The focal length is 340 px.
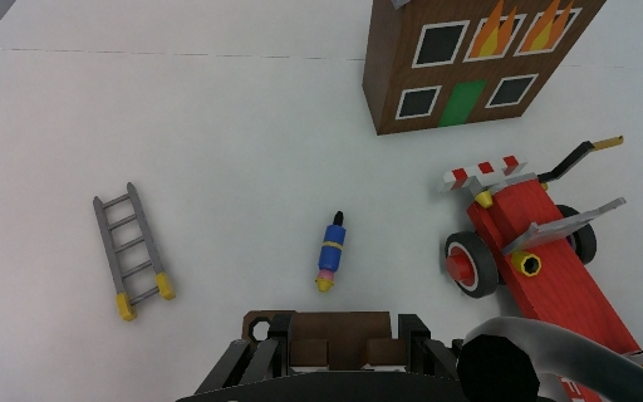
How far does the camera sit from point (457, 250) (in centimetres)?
24.4

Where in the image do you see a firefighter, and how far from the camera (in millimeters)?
(329, 259), 255 millimeters

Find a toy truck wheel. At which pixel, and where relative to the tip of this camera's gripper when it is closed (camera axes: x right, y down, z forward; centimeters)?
(471, 255), offset (9.1, -2.0, 8.6)

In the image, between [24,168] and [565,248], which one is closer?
[565,248]

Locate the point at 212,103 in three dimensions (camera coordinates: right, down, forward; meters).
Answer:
(-0.115, -0.103, 0.355)

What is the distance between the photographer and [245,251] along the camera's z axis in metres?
0.275

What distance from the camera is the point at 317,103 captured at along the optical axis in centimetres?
35.4

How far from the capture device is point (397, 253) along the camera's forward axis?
0.900ft

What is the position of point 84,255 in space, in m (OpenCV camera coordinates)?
(-0.194, 0.045, 0.275)

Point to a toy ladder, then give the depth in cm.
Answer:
[121,287], 25.2 cm

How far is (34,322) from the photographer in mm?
250

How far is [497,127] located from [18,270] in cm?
44.6

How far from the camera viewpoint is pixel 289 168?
0.315 meters

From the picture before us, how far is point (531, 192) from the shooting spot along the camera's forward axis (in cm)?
22.2

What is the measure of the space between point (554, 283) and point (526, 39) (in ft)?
0.594

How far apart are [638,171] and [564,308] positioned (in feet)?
0.653

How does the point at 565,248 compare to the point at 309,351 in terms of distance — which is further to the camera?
the point at 565,248

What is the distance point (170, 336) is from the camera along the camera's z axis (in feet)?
0.803

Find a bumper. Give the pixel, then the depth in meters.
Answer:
[506, 166], 0.261 meters

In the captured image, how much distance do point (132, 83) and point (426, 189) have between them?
33.3cm

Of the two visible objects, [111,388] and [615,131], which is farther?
[615,131]
